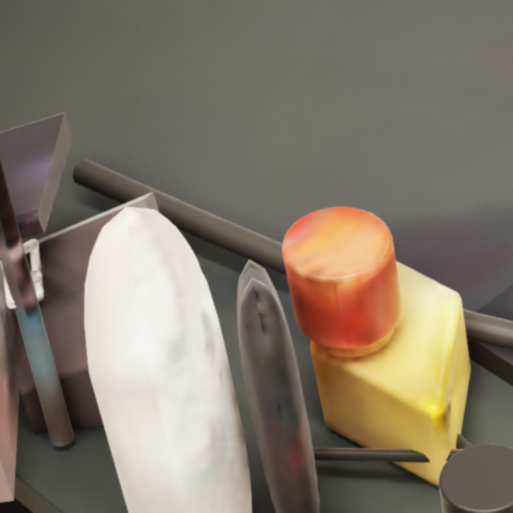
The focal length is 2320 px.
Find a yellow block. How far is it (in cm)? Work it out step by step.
Location: (410, 393)
Edges: (358, 208), (410, 472)
Span in pixels = sqrt((410 - 358)^2 + (472 - 208)^2) = 269 px
Real span: about 10.3 cm
Depth = focal length * real span / span in pixels = 2320 * 10.3 / 269 = 88.8 cm
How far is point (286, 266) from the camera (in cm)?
84.0
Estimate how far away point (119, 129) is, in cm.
106.2
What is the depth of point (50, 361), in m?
0.88
